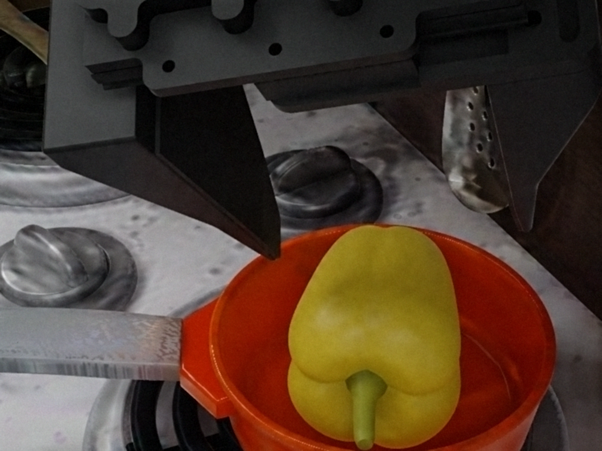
> Can you tell how far the stove knob seen at (317, 192) is from the camera?
1) 45 centimeters
2) 91 centimeters
3) 64 centimeters
4) 128 centimeters
1
> Which one's nearer, the yellow bell pepper seen at (371, 369) or pixel (335, 126)?
1) pixel (335, 126)
2) the yellow bell pepper seen at (371, 369)
2
> What distance is there between the stove knob seen at (317, 192) and pixel (3, 214)?
1) 5 centimeters
2) 11 centimeters
3) 16 centimeters
4) 8 centimeters
2
> What's the distance from my viewpoint to pixel (3, 214)?
1) 7 centimeters
2) 46 centimeters
3) 14 centimeters
4) 25 centimeters
2
> Find which of pixel (226, 254) and pixel (219, 334) lies farther from the camera.
1) pixel (219, 334)
2) pixel (226, 254)
2
> At what distance from the camera does pixel (354, 139) appear?
1) 80 centimeters
2) 50 centimeters
3) 31 centimeters
4) 130 centimeters
2
> pixel (56, 176) further than 90 centimeters from cam
1) Yes
2) No
2
> how far apart pixel (354, 139) and the yellow bell pepper seen at (371, 369)
1) 18 centimeters
2) 27 centimeters
1
